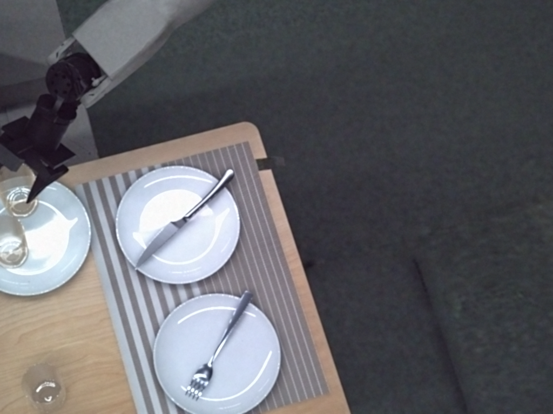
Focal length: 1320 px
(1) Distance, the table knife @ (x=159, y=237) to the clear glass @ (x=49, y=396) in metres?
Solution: approximately 0.31 meters
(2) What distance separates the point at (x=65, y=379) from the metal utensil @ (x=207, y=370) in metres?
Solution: approximately 0.22 meters
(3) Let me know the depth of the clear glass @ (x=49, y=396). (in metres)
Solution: approximately 2.06 meters
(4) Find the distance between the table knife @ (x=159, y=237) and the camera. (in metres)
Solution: approximately 2.14 meters
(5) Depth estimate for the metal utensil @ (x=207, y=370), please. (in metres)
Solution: approximately 2.09 meters
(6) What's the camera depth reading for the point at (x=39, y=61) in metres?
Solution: approximately 2.54 meters
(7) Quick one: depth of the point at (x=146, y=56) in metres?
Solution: approximately 1.95 meters
